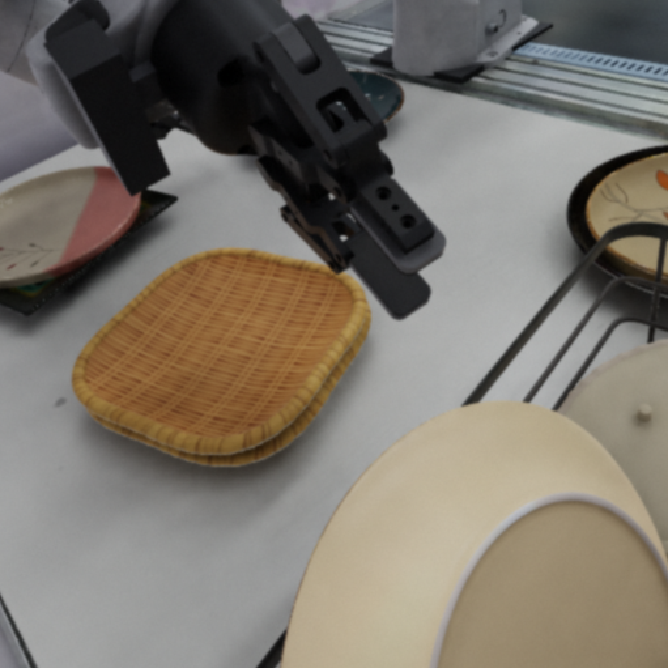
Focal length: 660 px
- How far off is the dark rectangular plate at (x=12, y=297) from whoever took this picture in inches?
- 24.3in
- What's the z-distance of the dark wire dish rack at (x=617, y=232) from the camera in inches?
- 15.8in
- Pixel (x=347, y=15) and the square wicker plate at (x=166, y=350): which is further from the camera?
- pixel (x=347, y=15)
